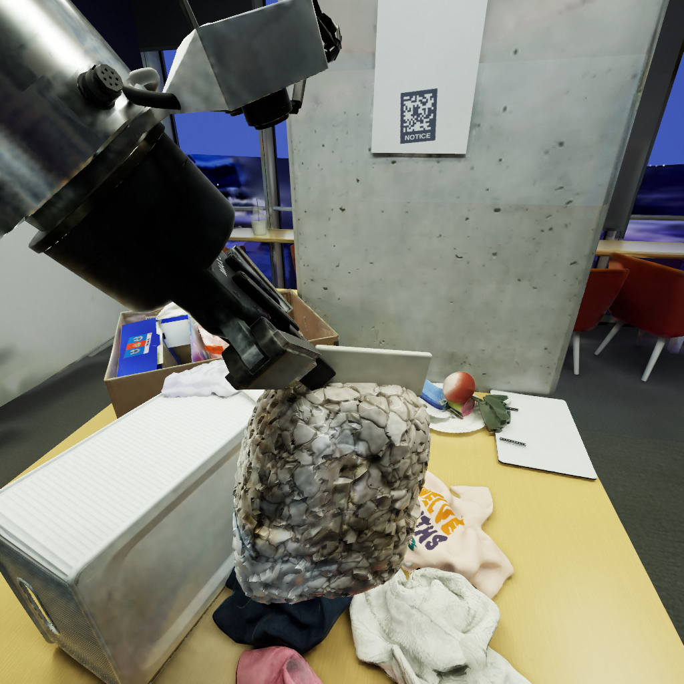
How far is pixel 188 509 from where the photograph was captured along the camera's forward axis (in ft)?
1.648

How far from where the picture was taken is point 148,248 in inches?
6.05

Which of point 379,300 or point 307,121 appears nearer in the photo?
point 307,121

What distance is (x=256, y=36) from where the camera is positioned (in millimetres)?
114

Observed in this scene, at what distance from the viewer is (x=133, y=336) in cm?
87.4

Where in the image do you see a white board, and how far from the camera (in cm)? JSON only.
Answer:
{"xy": [539, 437], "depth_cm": 92.0}

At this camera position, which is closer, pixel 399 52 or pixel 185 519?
pixel 185 519

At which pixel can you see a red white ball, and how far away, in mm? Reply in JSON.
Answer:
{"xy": [455, 383], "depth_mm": 963}

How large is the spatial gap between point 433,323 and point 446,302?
72 mm

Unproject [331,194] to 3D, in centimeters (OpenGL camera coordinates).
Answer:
(-2.6, 37.5, -96.0)

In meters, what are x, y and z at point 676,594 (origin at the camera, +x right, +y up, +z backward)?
(1.150, -0.870, -1.296)

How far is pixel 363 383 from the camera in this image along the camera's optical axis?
284 mm

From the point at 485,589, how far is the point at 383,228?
78.9 cm

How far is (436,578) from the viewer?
59.2 cm

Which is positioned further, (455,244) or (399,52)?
(455,244)

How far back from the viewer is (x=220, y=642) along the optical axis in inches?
21.55

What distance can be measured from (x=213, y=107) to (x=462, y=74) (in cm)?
87.4

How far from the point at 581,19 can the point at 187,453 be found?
40.91 inches

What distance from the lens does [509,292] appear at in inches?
38.34
